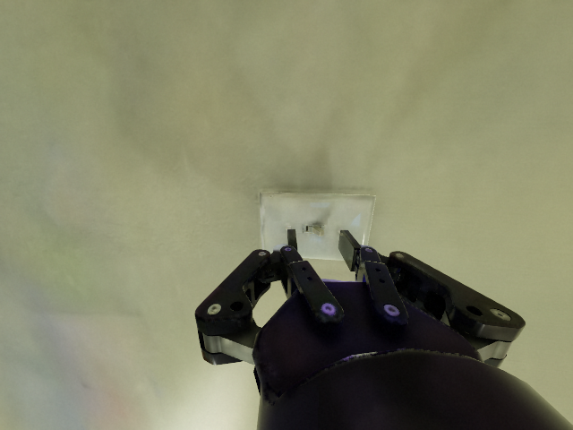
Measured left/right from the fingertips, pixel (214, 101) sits 0.104 m to the left.
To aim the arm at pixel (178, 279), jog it 0.190 m to the left and 0.091 m down.
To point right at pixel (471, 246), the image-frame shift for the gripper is down.
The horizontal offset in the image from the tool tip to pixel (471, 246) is 0.173 m to the right.
